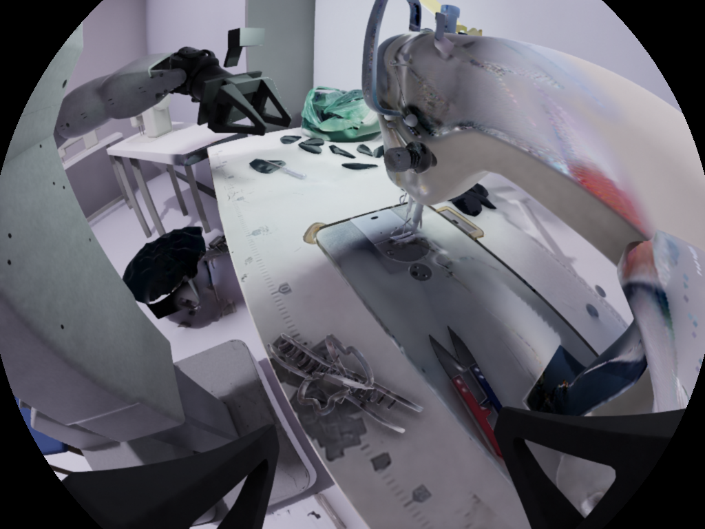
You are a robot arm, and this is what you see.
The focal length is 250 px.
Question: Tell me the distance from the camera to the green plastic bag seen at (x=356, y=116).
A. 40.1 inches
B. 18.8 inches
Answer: B. 18.8 inches

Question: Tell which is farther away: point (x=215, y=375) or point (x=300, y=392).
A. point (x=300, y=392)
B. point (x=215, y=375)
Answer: B. point (x=215, y=375)

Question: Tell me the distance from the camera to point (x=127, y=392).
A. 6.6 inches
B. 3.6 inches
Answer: A. 6.6 inches

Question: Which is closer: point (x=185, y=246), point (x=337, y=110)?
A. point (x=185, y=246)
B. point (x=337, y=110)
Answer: B. point (x=337, y=110)

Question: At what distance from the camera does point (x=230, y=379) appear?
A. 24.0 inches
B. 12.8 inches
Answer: A. 24.0 inches

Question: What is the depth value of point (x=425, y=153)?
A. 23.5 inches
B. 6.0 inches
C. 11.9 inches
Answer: B. 6.0 inches

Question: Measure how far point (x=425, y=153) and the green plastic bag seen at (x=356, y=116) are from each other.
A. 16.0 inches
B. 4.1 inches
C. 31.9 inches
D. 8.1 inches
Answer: A. 16.0 inches

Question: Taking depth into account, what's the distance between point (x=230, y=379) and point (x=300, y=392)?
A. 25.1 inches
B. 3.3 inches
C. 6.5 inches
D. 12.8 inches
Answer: A. 25.1 inches

